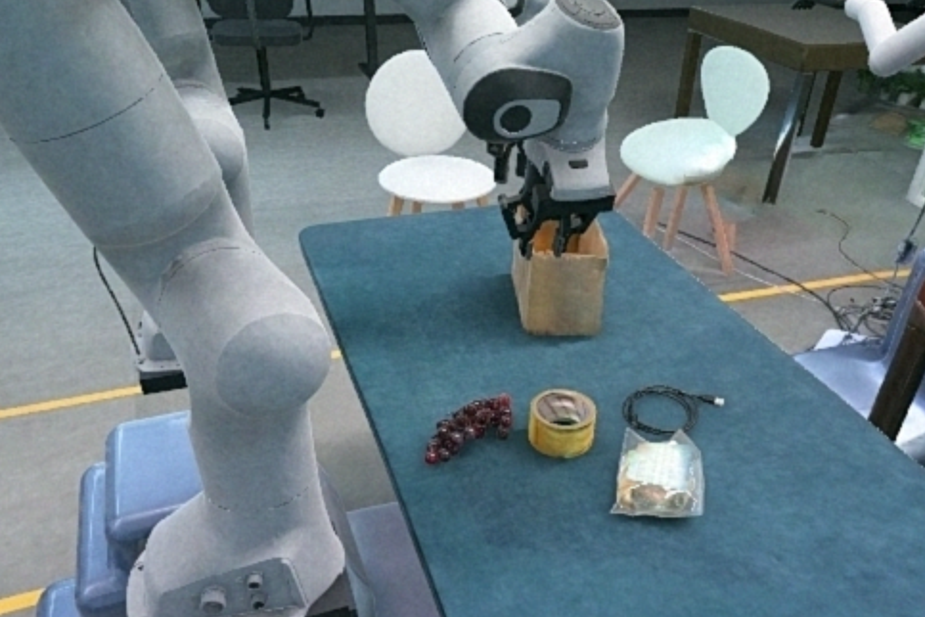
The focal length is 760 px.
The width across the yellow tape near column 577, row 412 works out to 0.09 m.
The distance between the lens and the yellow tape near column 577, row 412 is 1.11 m.
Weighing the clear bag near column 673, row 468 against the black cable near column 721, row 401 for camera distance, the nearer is the clear bag.
